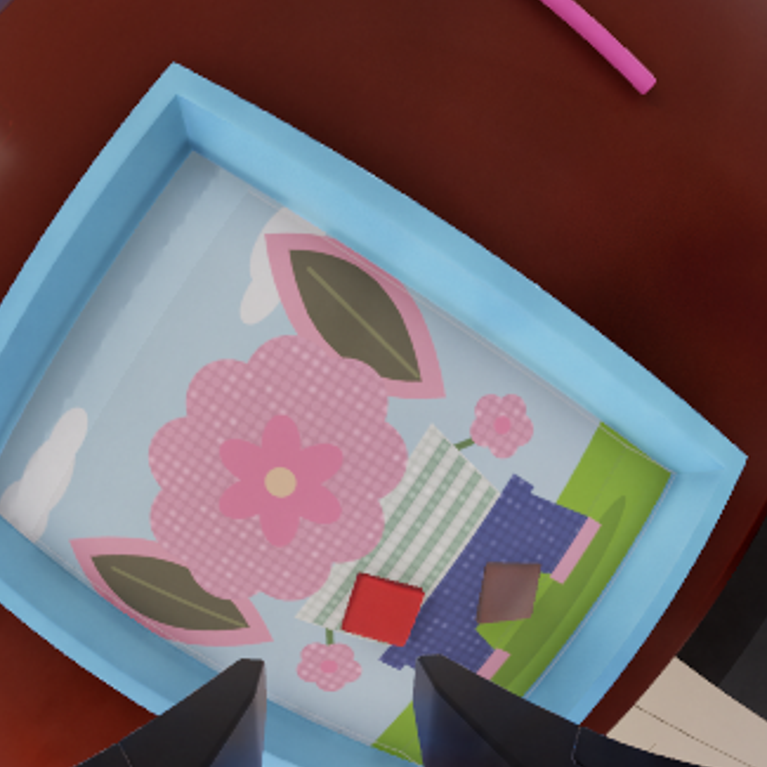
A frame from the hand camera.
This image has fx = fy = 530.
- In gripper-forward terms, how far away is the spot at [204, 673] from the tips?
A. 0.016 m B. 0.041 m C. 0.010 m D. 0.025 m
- B
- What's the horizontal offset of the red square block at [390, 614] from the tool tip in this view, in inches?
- 0.6 in right.
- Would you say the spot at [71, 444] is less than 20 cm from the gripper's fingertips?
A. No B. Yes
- B
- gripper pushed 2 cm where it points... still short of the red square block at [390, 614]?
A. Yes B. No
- A
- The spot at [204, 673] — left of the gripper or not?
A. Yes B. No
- A
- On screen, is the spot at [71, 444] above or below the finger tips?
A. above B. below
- A
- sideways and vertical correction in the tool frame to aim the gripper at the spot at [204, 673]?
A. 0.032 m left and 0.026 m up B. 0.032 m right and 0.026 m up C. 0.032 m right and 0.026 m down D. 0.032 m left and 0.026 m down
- D
